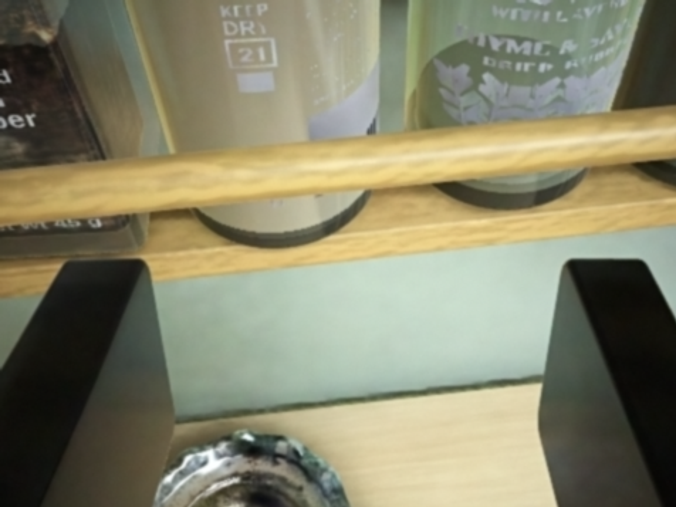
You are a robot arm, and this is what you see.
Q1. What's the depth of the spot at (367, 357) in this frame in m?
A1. I'd estimate 0.36 meters.

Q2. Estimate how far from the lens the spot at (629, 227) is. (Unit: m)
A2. It's roughly 0.19 meters from the lens.

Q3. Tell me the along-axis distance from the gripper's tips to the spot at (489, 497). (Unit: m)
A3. About 0.18 meters, forward only.

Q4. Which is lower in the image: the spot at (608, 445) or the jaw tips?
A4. The spot at (608, 445) is lower in the image.

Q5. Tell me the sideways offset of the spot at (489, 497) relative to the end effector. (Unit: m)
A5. From here, 0.06 meters right.

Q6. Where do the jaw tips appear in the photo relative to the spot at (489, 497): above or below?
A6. In the photo, the jaw tips are above the spot at (489, 497).

